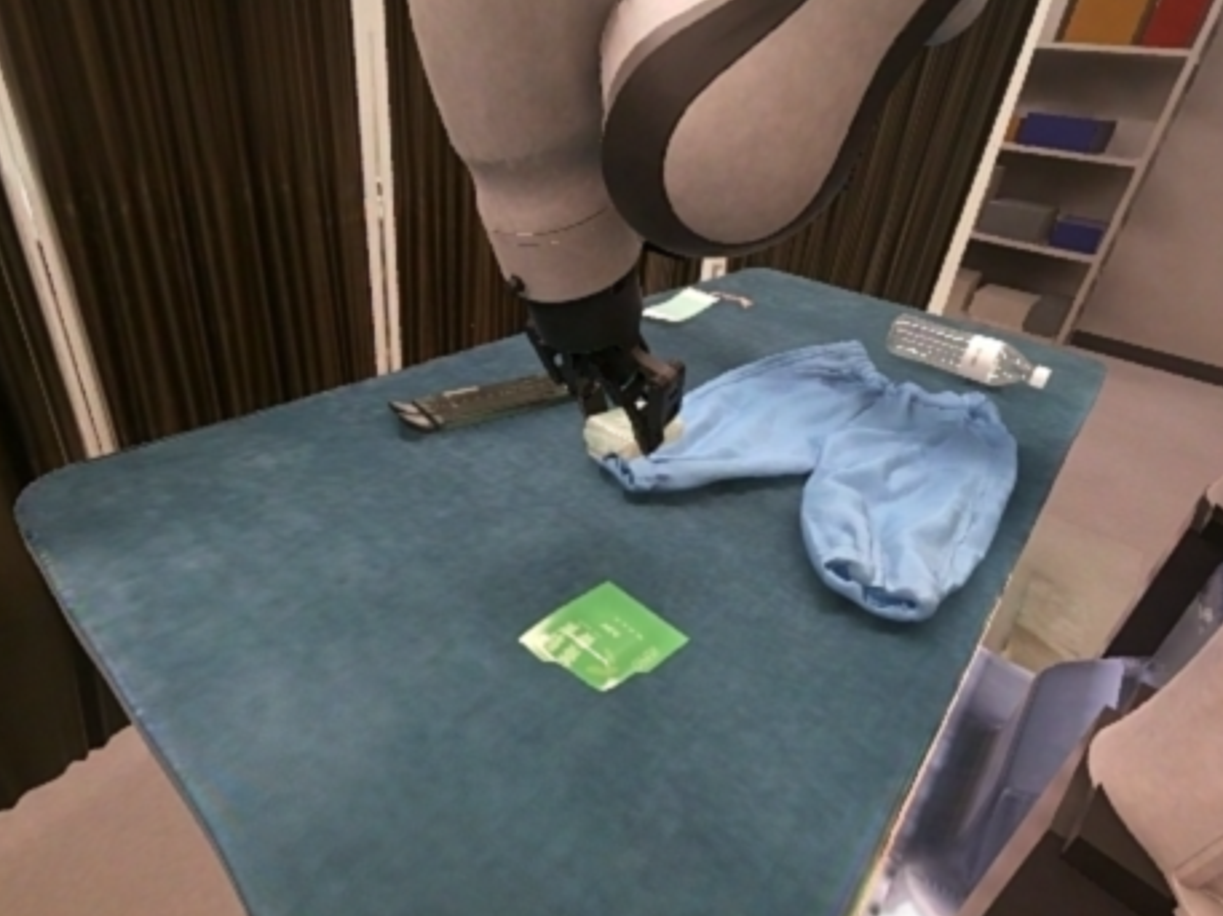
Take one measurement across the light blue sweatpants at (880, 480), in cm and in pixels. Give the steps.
Real size ≈ 36.6 cm
Edge pixels: (697, 388), (992, 536)
Apparent size = √((992 − 697)² + (536 − 388)²) = 330 px
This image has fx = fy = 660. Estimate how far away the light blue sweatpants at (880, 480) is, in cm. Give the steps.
Distance = focal length × real size / apparent size = 660 × 36.6 / 330 = 73.2 cm
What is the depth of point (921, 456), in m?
0.743
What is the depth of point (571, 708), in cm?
43.6
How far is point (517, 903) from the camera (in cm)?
33.3
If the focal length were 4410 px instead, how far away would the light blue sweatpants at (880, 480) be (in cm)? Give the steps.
Distance = focal length × real size / apparent size = 4410 × 36.6 / 330 = 489.1 cm
